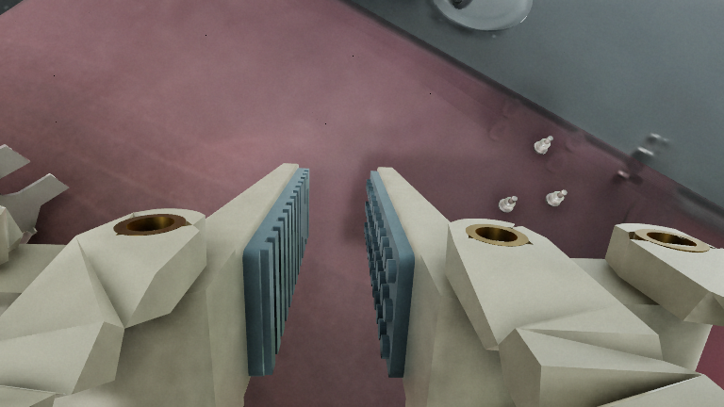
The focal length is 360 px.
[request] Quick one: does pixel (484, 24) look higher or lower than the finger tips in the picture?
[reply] Higher
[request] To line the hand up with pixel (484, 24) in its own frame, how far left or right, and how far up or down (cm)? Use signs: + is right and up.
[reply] [7.6, 6.4]
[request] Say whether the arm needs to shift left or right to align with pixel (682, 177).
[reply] right
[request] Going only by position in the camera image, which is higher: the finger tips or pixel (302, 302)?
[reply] The finger tips
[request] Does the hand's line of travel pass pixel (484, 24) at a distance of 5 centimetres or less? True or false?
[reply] False
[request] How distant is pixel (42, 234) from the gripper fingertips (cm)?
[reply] 11.8
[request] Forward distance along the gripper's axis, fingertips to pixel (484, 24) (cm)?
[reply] 11.3
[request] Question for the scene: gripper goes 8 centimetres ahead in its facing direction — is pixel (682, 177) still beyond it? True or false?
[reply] False
